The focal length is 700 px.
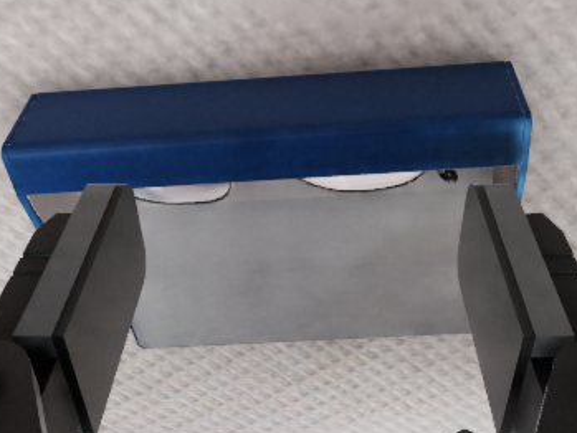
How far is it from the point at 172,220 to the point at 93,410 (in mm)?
168

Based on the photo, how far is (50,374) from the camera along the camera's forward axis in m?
0.09

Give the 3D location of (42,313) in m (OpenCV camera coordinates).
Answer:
(-0.033, 0.013, 0.095)

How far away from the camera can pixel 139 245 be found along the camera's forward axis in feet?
0.42

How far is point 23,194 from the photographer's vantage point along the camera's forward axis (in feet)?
0.72

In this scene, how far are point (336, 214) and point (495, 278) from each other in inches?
6.35

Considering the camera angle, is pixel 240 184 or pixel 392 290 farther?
pixel 392 290

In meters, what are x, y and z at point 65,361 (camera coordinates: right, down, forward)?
(-0.030, 0.019, 0.095)

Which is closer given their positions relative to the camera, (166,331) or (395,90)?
(395,90)

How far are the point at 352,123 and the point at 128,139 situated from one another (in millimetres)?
67

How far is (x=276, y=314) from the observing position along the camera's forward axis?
1.002ft

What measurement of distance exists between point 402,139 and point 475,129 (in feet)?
0.07

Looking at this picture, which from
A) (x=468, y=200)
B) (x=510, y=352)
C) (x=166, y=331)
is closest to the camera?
(x=510, y=352)

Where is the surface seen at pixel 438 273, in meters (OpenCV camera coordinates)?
(0.062, 0.023, 0.284)

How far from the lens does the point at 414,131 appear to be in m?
0.20

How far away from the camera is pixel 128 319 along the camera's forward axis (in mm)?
121

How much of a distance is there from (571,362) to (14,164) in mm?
178

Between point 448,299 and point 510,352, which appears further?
point 448,299

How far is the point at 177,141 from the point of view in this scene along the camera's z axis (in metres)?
0.21

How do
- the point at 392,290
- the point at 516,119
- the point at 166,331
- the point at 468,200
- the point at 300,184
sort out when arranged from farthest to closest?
the point at 166,331, the point at 392,290, the point at 300,184, the point at 516,119, the point at 468,200

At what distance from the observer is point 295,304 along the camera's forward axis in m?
0.30

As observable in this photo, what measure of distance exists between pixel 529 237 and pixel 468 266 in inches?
0.69

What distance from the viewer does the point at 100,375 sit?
0.11m
